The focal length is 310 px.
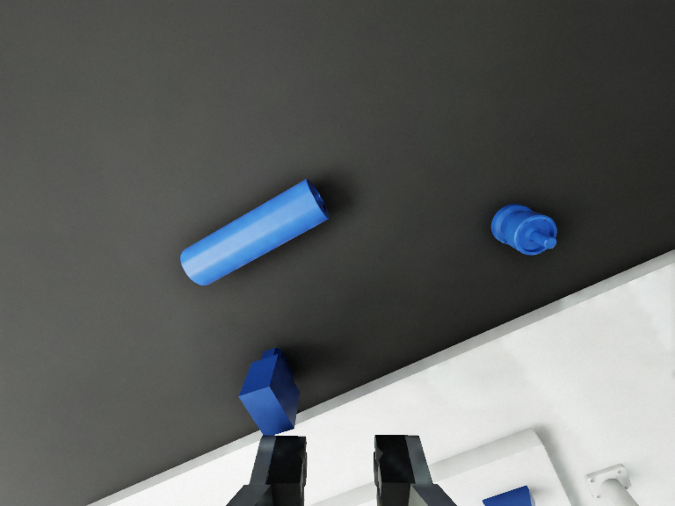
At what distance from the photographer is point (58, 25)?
92 mm

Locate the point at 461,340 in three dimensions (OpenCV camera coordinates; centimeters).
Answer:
(5.1, 3.6, 12.9)

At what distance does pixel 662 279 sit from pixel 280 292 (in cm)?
13.8

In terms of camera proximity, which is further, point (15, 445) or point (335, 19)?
point (15, 445)

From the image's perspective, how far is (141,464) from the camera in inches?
6.08

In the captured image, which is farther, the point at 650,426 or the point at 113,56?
the point at 650,426

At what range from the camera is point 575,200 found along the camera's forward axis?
0.109 metres

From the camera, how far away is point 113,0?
0.090 metres

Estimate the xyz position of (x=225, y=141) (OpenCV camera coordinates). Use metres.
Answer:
(-0.037, -0.036, 0.103)

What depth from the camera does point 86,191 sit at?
10.8 centimetres

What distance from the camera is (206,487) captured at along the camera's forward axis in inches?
5.91

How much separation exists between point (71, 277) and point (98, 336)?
2.7 centimetres

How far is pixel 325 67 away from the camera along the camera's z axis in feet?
0.312

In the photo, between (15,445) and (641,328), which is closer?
(641,328)

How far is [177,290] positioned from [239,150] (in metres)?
0.059

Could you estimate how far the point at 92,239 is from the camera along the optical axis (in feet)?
0.375

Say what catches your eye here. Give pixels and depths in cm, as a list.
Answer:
- small blue cylindrical component (527, 233): 9.8 cm
- slim blue cylinder (223, 247): 10.0 cm

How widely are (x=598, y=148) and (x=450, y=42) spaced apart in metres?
0.060
